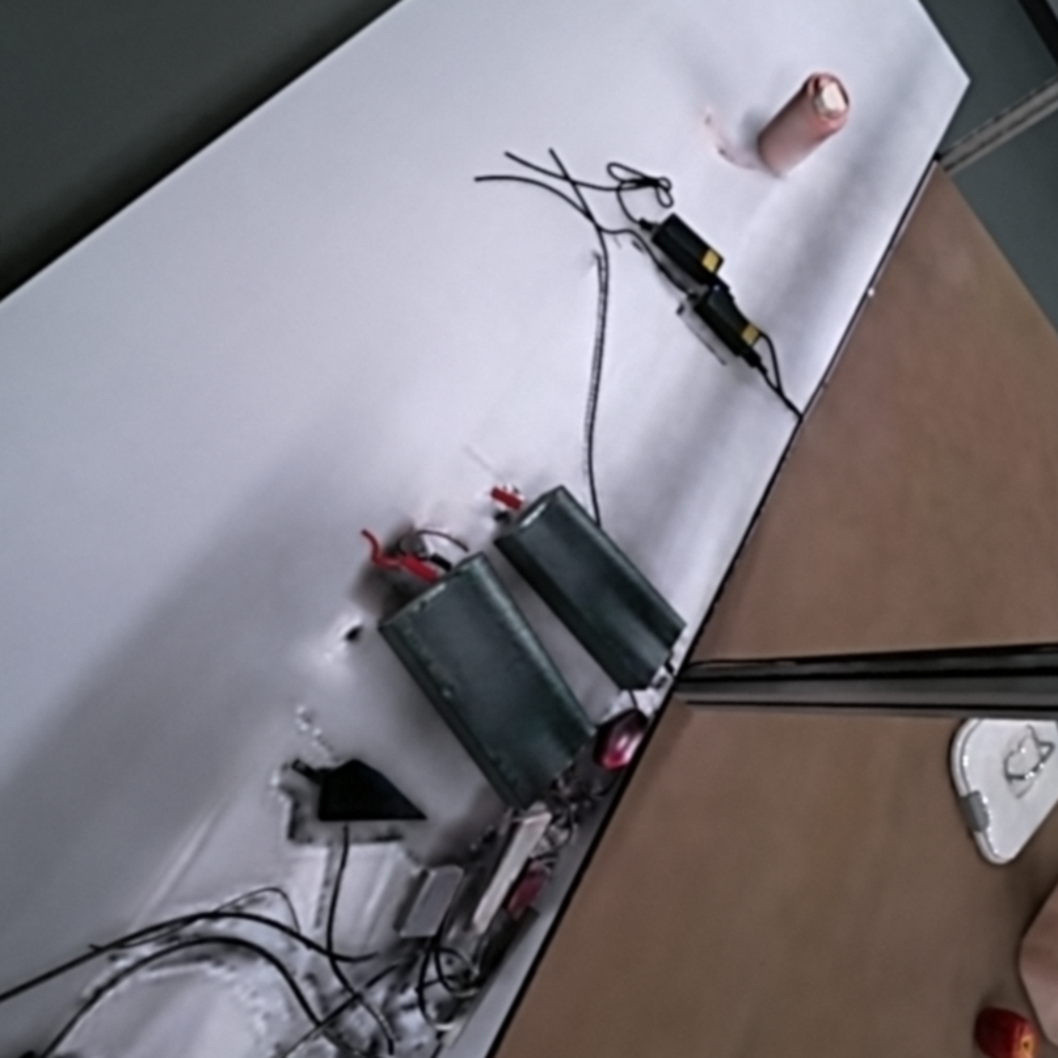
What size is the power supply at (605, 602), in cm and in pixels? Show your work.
True size ≈ 23.6 cm
Opposite edges: (524, 511), (661, 666)
Apparent size = sqrt((661 - 524)^2 + (666 - 511)^2) = 207 px
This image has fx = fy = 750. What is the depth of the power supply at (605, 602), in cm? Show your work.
Distance from the camera = focal length * true size / apparent size = 750 * 23.6 / 207 = 85.5 cm
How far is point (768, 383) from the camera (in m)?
1.097
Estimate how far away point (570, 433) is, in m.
0.908
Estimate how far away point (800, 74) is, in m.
1.273
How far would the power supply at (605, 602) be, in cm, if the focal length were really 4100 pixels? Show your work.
Distance from the camera = focal length * true size / apparent size = 4100 * 23.6 / 207 = 467.4 cm
